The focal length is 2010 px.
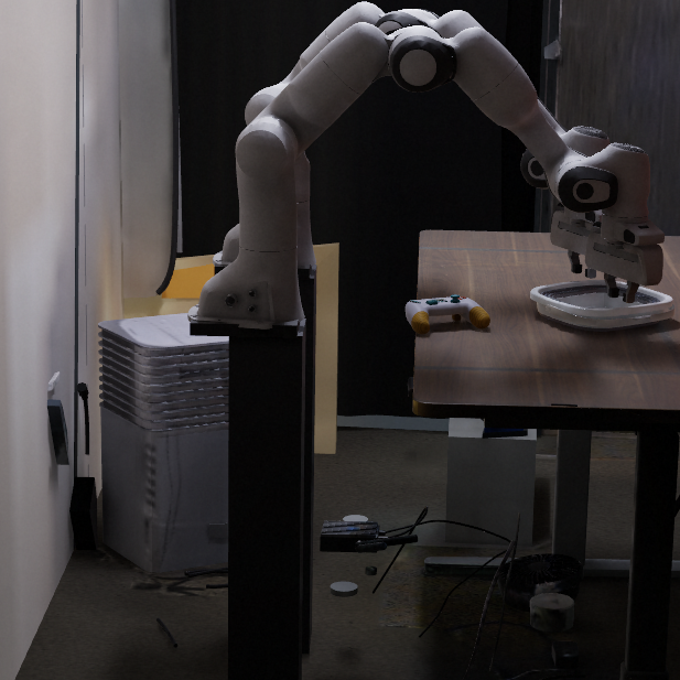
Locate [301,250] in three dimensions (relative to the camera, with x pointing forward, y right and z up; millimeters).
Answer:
(4307, -83, 191)

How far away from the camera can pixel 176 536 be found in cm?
497.8

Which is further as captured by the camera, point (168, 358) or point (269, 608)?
point (168, 358)

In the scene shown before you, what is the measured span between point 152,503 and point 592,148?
5.133 ft

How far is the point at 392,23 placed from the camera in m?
4.04

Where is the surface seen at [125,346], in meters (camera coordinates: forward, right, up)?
(4.911, -0.525, -0.016)

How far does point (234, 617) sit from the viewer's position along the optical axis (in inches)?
156.03

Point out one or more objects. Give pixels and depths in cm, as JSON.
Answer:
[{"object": "game controller", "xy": [454, 303], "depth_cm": 388.5}]

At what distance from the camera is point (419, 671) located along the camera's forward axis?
14.555 feet

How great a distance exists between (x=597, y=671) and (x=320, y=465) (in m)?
1.57

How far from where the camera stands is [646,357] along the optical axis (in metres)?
3.70

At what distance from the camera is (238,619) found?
3.96m

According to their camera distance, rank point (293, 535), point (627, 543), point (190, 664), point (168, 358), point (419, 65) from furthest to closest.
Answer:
point (627, 543) > point (168, 358) > point (190, 664) > point (293, 535) > point (419, 65)

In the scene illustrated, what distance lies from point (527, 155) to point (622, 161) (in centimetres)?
31.7

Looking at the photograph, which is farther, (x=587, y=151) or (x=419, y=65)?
(x=587, y=151)

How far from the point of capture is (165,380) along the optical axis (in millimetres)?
4860

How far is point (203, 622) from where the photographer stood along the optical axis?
4690 millimetres

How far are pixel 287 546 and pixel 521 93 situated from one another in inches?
38.83
